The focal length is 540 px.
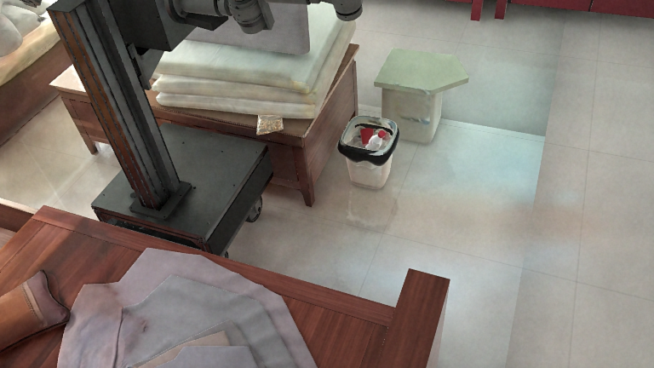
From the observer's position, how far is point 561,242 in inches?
90.05

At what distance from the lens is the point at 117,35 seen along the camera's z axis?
1.58 meters

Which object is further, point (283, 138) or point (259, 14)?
point (283, 138)

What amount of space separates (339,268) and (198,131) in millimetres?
842

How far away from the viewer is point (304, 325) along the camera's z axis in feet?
5.64

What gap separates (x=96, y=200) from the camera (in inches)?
82.30

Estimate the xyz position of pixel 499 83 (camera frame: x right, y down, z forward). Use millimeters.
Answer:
(981, -574, 3078)

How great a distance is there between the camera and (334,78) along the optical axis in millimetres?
2433

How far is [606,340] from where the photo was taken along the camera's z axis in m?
1.97

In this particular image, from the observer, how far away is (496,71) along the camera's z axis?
3154 millimetres

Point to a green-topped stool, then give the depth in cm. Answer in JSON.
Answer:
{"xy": [421, 88], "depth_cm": 252.8}

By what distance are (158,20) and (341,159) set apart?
1.32 metres

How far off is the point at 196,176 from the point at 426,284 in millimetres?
1060

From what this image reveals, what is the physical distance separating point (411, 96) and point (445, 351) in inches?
47.02

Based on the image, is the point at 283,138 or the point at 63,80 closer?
the point at 283,138

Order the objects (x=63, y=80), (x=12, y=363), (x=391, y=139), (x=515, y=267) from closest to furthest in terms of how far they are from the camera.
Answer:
(x=12, y=363), (x=515, y=267), (x=391, y=139), (x=63, y=80)

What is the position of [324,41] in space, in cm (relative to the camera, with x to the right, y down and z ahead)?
(-1.3, -61.7, 234.1)

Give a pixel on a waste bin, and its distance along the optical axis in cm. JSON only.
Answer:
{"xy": [370, 169], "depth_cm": 246.8}

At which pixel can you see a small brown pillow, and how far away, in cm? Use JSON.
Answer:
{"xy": [21, 318], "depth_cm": 175.0}

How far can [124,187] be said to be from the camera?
2128mm
